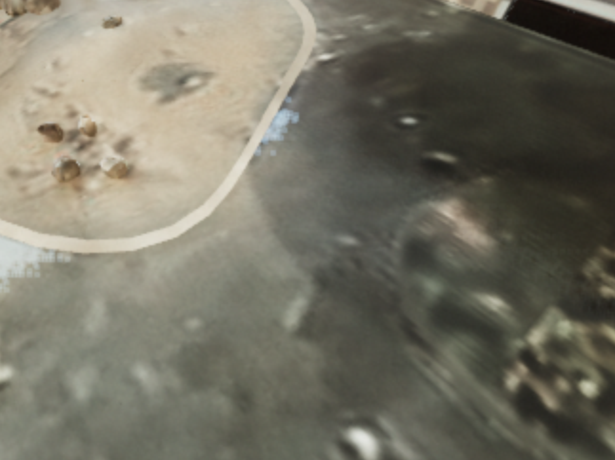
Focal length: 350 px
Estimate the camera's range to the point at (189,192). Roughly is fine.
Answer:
7 cm
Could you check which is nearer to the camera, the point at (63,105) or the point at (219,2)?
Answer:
The point at (63,105)
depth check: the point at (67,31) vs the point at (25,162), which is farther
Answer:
The point at (67,31)
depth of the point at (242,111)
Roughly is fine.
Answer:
9 cm
